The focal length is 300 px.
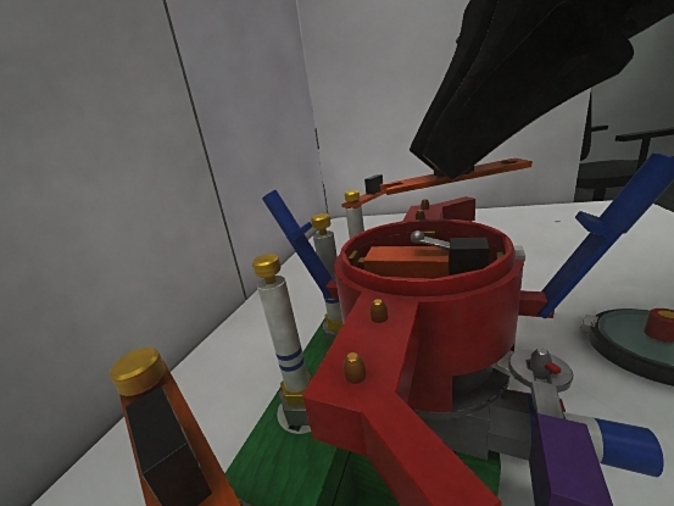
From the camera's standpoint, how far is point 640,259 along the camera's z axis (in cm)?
38.9

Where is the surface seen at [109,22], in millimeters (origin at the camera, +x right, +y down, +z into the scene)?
(-197, -197, 247)

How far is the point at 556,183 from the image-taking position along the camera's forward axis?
0.611 meters

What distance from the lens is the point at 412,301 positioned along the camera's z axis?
0.106 metres

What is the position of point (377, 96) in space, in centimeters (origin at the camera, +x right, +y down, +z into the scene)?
(8.1, -32.7, 64.3)

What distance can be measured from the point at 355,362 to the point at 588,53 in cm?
14.7

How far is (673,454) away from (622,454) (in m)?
0.124

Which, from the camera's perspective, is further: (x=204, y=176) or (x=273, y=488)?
(x=204, y=176)

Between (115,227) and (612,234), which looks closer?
(612,234)

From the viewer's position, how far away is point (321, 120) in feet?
2.277

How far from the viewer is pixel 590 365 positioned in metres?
0.250

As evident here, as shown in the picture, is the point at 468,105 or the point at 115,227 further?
the point at 115,227

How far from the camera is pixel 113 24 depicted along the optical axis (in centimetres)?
25.1

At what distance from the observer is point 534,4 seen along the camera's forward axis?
4.46 inches

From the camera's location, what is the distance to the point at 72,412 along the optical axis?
0.217 meters

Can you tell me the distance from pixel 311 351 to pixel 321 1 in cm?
69.7

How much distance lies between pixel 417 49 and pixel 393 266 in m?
0.615
